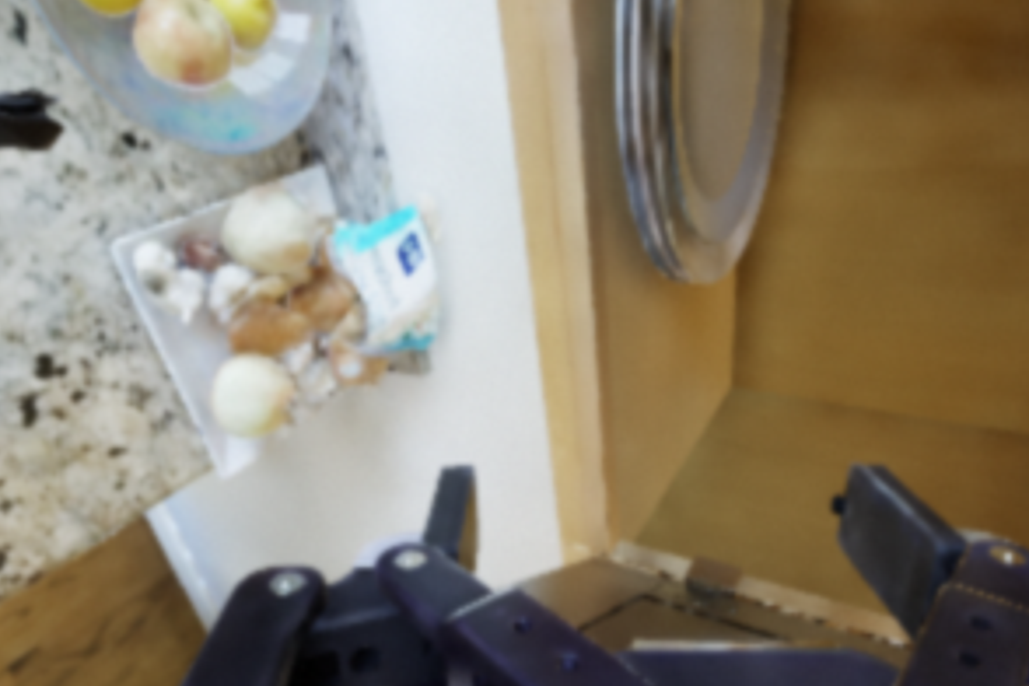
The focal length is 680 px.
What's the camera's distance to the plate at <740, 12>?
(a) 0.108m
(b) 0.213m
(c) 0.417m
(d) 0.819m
c
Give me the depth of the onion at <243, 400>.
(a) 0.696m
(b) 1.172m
a
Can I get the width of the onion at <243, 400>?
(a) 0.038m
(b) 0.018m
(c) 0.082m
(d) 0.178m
c
